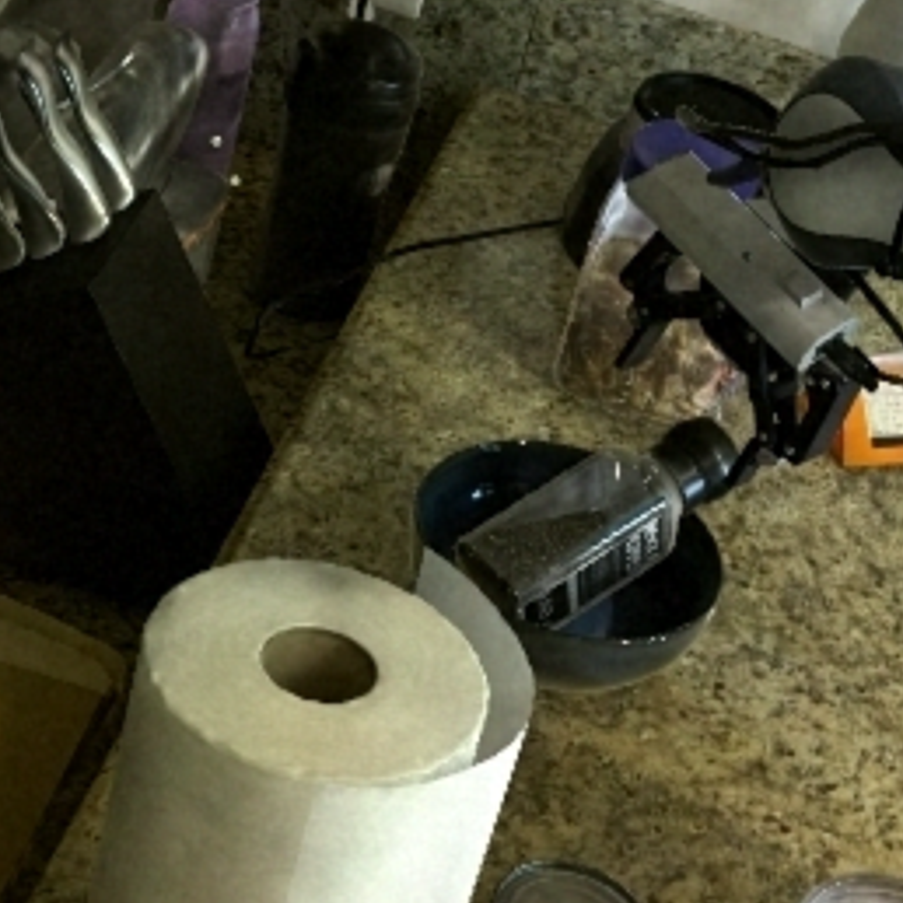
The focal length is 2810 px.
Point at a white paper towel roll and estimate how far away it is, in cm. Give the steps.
Pixel: (369, 761)
Edge pixels: (122, 738), (496, 815)
Size in pixels = √((496 − 122)² + (815 − 738)²) = 382 px
Actual size ≈ 15.2 cm
Depth = focal length × actual size ÷ size in pixels = 2810 × 15.2 ÷ 382 = 111.8 cm
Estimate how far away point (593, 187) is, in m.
1.997
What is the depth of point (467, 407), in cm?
182.2
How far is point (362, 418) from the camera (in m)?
1.778
